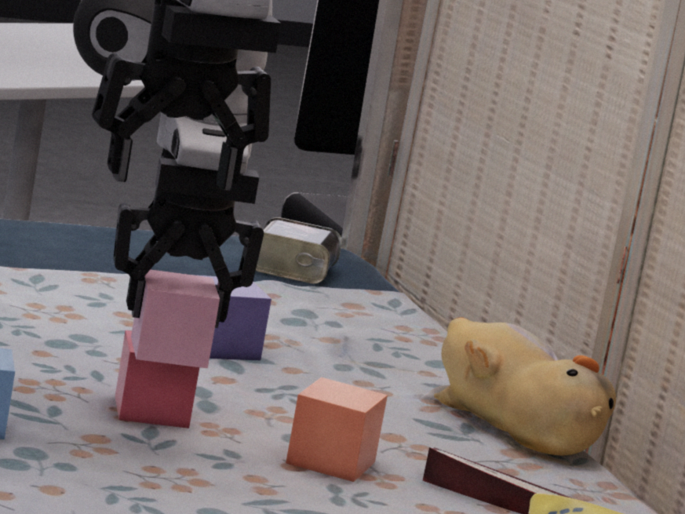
The distance of the pink cube at (191, 328) from the orange cube at (331, 441) is about 0.18 metres.
The Euclidean distance from pixel (494, 188) to the dark red slab at (457, 468) measures 0.65 metres.
Pixel (89, 385) has a depth from the camera of 2.66 metres.
Seen from the camera, the yellow plush toy at (549, 401) lies at a depth of 2.65 metres.
Of pixel (362, 154) and the orange cube at (331, 441), the one farther from the camera is pixel (362, 154).
